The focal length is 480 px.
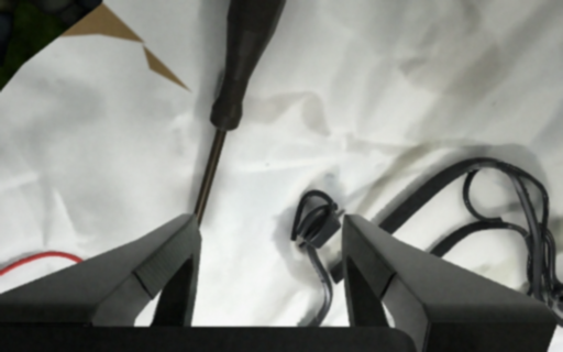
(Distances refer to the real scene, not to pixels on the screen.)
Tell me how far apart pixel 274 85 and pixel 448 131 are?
0.105 metres

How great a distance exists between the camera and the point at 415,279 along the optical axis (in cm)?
8.9

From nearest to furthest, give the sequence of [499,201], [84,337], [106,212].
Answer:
1. [84,337]
2. [106,212]
3. [499,201]

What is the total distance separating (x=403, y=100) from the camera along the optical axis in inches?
10.30

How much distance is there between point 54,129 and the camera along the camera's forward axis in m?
0.245

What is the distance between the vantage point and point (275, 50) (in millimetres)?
240

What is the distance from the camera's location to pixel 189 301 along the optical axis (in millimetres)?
138

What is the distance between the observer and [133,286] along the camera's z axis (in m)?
0.094

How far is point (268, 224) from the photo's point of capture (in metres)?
0.290

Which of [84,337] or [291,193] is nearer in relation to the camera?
[84,337]

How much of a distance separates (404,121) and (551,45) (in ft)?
0.284

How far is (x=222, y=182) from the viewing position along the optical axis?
272mm

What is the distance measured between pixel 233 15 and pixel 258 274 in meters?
0.164

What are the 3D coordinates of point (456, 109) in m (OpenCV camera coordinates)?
(0.098, -0.037, 0.268)

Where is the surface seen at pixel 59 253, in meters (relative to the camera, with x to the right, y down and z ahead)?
(-0.129, 0.045, 0.280)

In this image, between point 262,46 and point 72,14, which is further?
point 72,14

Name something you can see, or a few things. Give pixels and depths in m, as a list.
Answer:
- black cable (318,217): 0.282 m
- black handled screwdriver (245,20): 0.210 m

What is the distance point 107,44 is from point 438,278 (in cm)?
19.7
